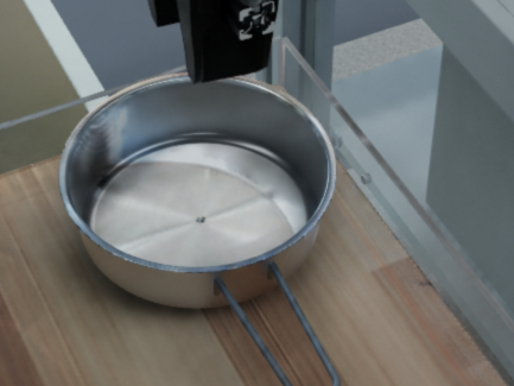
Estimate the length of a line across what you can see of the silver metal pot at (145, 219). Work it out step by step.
Physical size ≈ 8.1 cm
Opposite edges: (83, 240), (317, 234)
Size in the image = √((317 − 83)² + (240 − 234)²) = 234 px
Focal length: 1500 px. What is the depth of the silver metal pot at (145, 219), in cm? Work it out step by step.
Depth = focal length × physical size ÷ size in the image = 1500 × 8.1 ÷ 234 = 51.9 cm
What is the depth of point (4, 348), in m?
0.503
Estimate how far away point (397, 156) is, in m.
1.025
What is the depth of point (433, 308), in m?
0.517
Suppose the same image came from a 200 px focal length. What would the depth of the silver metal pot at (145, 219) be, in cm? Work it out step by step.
Depth = focal length × physical size ÷ size in the image = 200 × 8.1 ÷ 234 = 6.9 cm
